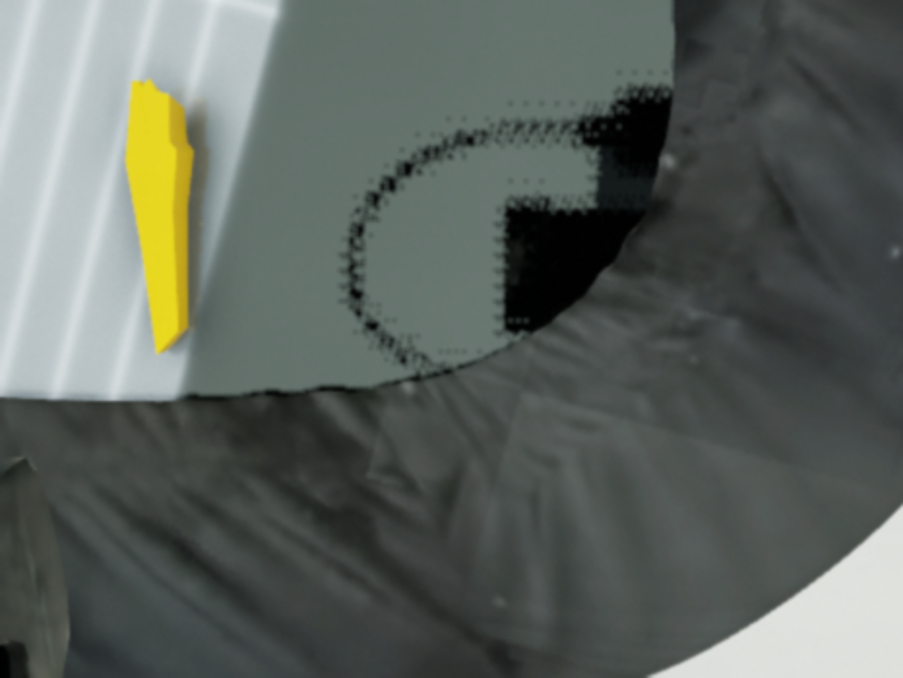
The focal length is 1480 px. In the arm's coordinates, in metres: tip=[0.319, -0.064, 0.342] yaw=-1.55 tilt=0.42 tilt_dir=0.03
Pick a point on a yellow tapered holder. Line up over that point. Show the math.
Yellow tapered holder: at (152, 132)
Where the gripper would land: (642, 258)
Gap right in the picture ≈ -0.118 m
Gap up in the picture ≈ 0.031 m
Picture right, in the arm's axes = (cos(yaw), sin(yaw)) = (cos(-1.55), sin(-1.55)) = (0.021, -1.000)
Picture up, in the arm's axes = (-sin(yaw), cos(yaw)) = (1.000, 0.021)
Move = gap right × picture right + gap up × picture up = -0.118 × (0.021, -1.000) + 0.031 × (1.000, 0.021) = (0.029, 0.119) m
Goal = tip + move = (0.319, -0.064) + (0.029, 0.119) = (0.348, 0.055) m
Distance to move = √(0.029² + 0.119²) = 0.122 m
Lined up to begin with (within 0.02 m)? 0.122 ≥ 0.02, so no
